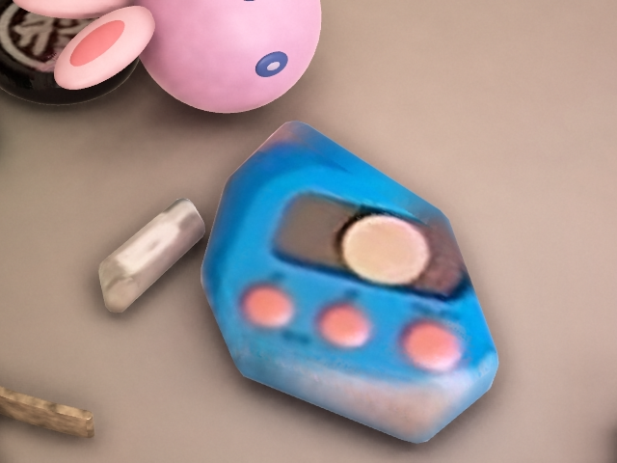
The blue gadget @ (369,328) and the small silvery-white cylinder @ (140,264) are 5.9 cm apart.
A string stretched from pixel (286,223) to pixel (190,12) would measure 5.9 cm.
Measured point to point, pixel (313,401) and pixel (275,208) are 4.9 cm apart.
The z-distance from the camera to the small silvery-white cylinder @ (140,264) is 28.7 cm.
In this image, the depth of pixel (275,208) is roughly 28.9 cm.
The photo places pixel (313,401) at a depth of 26.8 cm.
